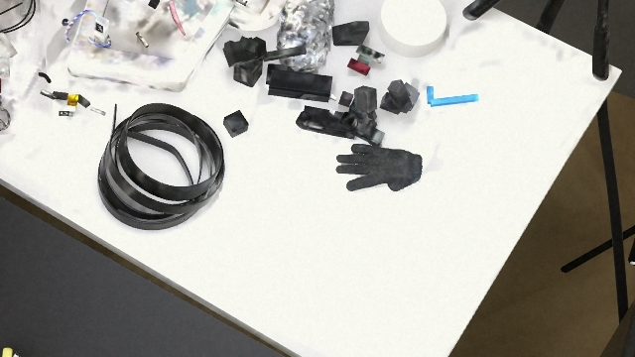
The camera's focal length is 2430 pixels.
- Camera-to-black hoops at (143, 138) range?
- Approximately 14.4 feet.
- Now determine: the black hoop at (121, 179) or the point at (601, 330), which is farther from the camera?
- The point at (601, 330).
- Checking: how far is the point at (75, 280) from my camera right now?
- Approximately 13.9 feet.
